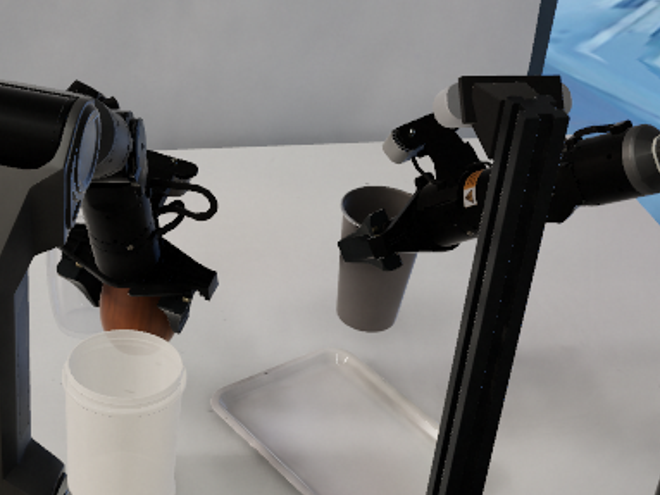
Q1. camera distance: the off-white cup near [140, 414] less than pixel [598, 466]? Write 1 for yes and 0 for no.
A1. 1

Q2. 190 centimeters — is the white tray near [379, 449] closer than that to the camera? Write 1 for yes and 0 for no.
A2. 1

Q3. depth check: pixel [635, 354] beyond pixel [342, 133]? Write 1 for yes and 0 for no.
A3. 0

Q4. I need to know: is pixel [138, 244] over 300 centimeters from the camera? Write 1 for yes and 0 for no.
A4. 0

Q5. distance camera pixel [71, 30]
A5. Around 169 centimeters.

